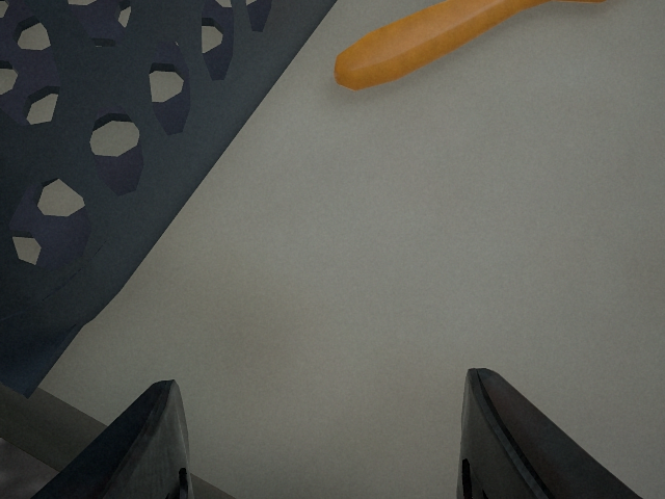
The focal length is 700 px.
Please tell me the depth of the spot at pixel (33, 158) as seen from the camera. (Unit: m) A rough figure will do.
0.10 m or so.
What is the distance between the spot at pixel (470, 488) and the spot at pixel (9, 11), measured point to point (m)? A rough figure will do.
It comes to 0.17 m.
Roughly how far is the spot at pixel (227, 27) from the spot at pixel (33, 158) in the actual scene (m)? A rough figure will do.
About 0.10 m, straight-line.
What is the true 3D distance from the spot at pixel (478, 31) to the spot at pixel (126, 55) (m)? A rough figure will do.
They're about 0.11 m apart.
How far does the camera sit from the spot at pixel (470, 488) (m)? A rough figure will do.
Roughly 0.09 m from the viewpoint.
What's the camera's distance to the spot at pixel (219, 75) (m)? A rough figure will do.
The spot at pixel (219, 75) sits about 0.18 m away.
